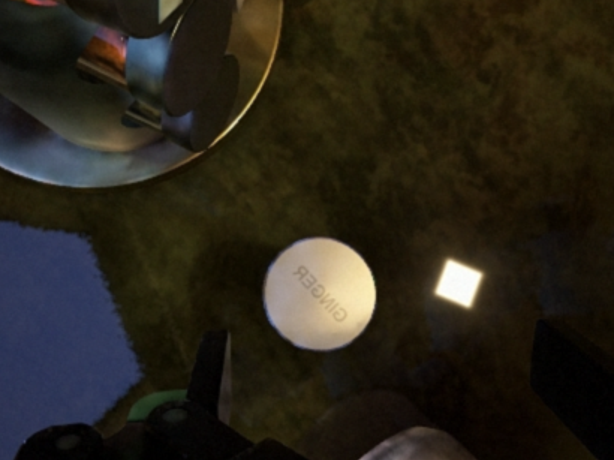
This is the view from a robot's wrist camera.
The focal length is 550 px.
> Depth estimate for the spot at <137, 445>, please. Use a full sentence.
In this image, the depth of the spot at <137, 445> is roughly 4.1 inches.
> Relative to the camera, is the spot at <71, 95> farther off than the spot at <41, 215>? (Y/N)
N
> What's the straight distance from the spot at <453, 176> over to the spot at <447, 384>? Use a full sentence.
Measured in 3D, the distance from the spot at <453, 176> to the spot at <447, 384> is 4.5 inches.
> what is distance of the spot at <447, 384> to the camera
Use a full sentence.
In camera coordinates, the spot at <447, 384> has a depth of 11.9 inches.
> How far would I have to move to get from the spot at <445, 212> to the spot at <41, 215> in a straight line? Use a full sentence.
The straight-line distance between the spot at <445, 212> and the spot at <41, 215> is 8.7 inches.
